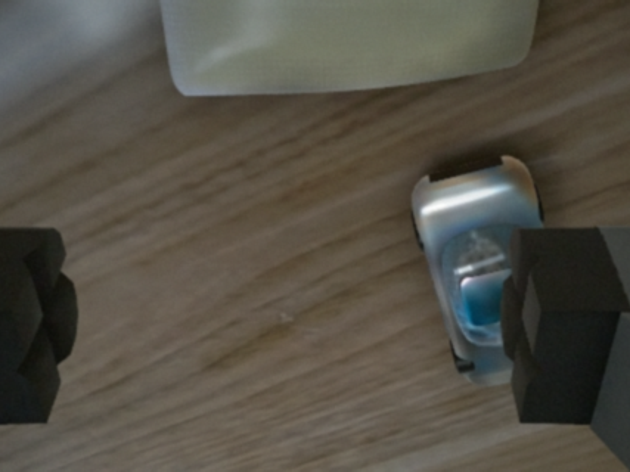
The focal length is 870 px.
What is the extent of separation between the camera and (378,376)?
0.848ft

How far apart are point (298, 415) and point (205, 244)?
0.071 metres

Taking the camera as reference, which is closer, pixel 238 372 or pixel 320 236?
pixel 320 236

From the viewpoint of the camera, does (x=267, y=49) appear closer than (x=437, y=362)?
Yes

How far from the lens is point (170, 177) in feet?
0.709

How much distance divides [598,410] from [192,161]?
0.137 meters

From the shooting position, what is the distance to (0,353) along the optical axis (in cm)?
9.4

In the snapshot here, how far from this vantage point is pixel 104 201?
22.0 cm

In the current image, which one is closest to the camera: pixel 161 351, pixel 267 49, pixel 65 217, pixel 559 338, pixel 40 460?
pixel 559 338

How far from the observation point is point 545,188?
218mm

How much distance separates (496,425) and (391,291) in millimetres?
66

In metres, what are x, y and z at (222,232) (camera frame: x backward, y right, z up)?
(-0.226, -0.024, 0.001)

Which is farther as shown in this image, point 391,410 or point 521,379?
point 391,410

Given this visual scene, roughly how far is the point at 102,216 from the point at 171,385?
0.063 metres

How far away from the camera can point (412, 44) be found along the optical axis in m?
0.176

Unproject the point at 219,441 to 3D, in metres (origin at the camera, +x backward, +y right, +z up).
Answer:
(-0.276, -0.030, -0.065)

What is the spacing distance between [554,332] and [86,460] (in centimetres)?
22.3

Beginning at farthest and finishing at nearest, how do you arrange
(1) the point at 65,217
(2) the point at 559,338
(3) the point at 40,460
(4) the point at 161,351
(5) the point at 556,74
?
(3) the point at 40,460 > (4) the point at 161,351 > (1) the point at 65,217 > (5) the point at 556,74 > (2) the point at 559,338

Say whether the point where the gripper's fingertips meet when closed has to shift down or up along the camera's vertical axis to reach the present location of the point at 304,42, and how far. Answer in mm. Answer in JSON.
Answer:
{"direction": "up", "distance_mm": 42}

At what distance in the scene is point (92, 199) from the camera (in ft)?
0.722

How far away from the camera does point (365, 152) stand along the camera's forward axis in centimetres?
21.2

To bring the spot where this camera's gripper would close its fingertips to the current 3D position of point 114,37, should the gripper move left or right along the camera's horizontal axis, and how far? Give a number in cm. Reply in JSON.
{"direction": "left", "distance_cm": 4.1}

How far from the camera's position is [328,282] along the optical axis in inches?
9.31

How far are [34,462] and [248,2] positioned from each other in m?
0.180

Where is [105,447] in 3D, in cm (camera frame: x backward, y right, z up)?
(-27.7, -6.6, -6.7)

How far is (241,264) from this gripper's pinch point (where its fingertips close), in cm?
12.4

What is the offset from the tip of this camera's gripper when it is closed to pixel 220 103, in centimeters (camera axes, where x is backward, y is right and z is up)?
(-9.4, -1.9, 3.4)
